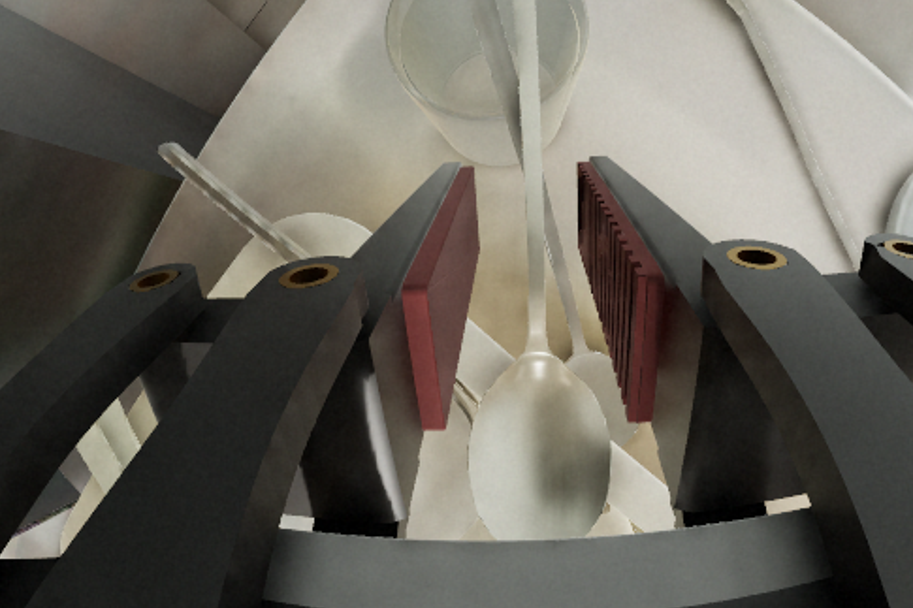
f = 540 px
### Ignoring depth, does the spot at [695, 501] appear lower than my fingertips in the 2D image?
Yes.

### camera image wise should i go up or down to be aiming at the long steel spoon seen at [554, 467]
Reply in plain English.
Move the hand down.

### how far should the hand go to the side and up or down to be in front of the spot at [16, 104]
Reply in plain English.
That's 27.1 centimeters to the left and 4.0 centimeters up.

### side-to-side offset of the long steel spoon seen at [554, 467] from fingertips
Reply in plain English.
Maybe 1.2 centimeters to the right.

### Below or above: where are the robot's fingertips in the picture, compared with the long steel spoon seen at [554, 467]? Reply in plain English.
The robot's fingertips appear above the long steel spoon seen at [554, 467] in the picture.

